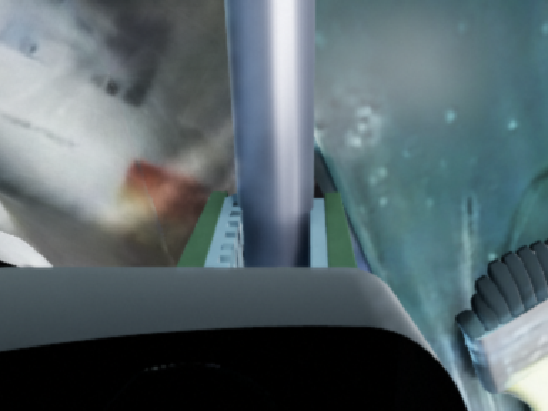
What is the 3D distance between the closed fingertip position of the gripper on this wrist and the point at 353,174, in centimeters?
7.8

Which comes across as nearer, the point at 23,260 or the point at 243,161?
the point at 243,161

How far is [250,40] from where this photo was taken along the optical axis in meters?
0.09

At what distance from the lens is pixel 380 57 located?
176 millimetres

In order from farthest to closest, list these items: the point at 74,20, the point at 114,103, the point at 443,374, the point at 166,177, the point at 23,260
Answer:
the point at 166,177, the point at 114,103, the point at 74,20, the point at 23,260, the point at 443,374

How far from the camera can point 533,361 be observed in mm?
228

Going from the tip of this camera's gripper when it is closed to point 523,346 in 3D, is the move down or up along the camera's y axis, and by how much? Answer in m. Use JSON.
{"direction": "down", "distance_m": 0.054}

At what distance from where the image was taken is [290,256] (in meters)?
0.11

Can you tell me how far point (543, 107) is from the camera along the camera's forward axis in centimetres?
20.1

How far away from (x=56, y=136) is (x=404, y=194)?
1.730 ft

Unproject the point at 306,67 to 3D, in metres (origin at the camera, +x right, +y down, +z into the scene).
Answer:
(0.006, -0.024, 0.091)

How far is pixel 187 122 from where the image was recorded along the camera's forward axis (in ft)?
2.14

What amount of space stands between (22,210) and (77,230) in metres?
0.07

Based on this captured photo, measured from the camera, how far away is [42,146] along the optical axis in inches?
24.58

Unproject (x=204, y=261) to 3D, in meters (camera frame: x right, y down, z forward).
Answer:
(-0.012, 0.010, 0.090)

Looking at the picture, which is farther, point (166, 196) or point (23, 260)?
point (166, 196)

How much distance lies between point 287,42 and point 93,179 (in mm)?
605

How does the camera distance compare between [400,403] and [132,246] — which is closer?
[400,403]

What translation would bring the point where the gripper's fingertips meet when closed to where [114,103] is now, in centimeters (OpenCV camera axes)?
(-18.6, -12.7, 50.8)

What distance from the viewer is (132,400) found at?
31 millimetres

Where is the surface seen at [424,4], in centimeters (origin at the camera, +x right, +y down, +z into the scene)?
(5.1, -6.8, 17.4)

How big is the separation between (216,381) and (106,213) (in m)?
0.67

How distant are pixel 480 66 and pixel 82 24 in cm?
51.6

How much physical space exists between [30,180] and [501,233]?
1.858 feet

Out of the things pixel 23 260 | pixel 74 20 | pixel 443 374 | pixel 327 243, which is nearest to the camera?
pixel 443 374

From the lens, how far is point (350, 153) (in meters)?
0.18

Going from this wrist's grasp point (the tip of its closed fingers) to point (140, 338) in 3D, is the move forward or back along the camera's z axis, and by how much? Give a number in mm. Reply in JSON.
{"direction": "back", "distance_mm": 87}
